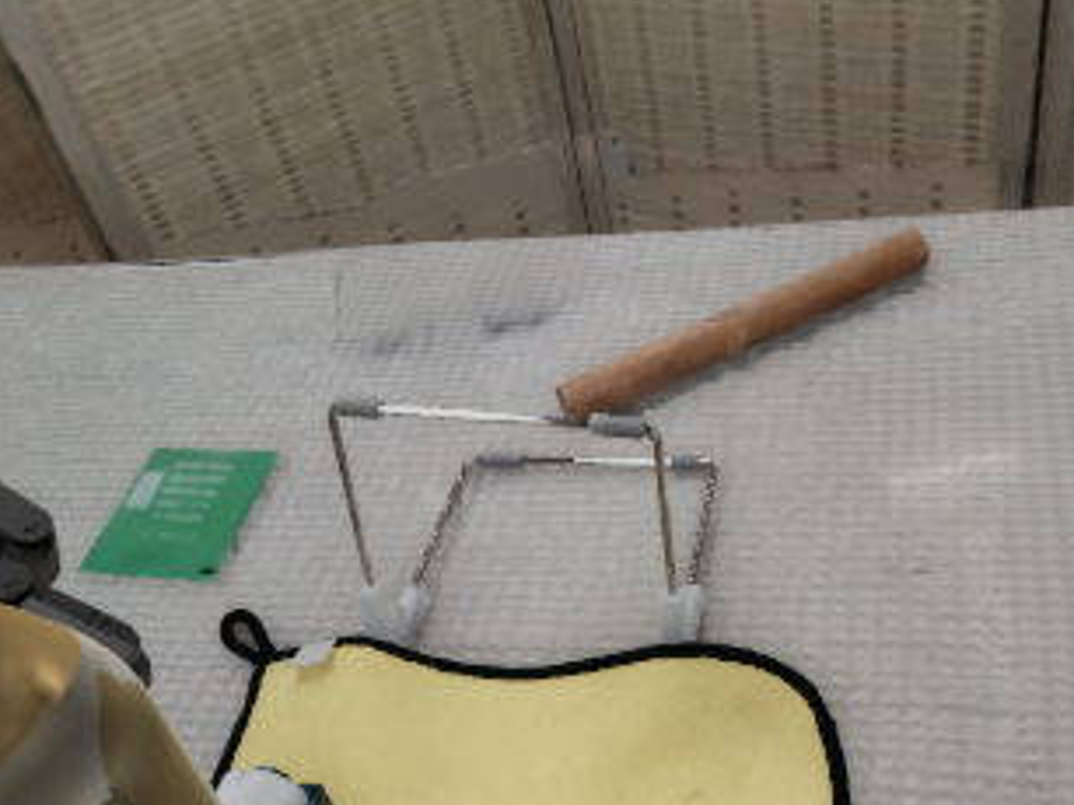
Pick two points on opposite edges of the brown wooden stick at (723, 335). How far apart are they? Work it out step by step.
Actual span: about 23.8 cm
Endpoints: (561, 409), (926, 243)
Apparent span = sqrt((926 - 561)^2 + (409 - 243)^2) = 401 px
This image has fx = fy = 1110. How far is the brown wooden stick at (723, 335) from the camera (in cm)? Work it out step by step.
Distance = focal length * actual span / apparent span = 1110 * 23.8 / 401 = 65.9 cm
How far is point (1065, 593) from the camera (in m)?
0.484
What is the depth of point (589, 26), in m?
1.072
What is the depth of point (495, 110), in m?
1.111
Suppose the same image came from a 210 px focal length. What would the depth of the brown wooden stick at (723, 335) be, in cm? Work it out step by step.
Distance = focal length * actual span / apparent span = 210 * 23.8 / 401 = 12.5 cm
